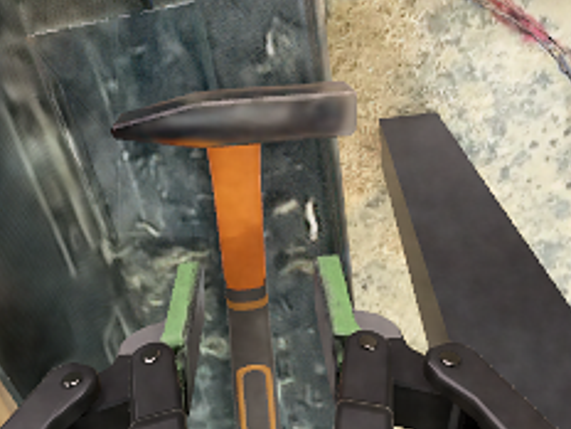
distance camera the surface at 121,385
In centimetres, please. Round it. Close to 12 centimeters.
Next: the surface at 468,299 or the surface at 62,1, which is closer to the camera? The surface at 62,1 is closest.
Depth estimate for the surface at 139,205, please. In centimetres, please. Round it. Maybe 22 centimeters.
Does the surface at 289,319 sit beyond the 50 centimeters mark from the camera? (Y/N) N
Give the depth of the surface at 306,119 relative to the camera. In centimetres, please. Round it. I'd estimate 18 centimeters.
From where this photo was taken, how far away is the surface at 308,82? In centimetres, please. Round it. Somewhere near 19 centimeters.
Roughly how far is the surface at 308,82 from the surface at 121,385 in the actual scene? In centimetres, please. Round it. roughly 14 centimeters
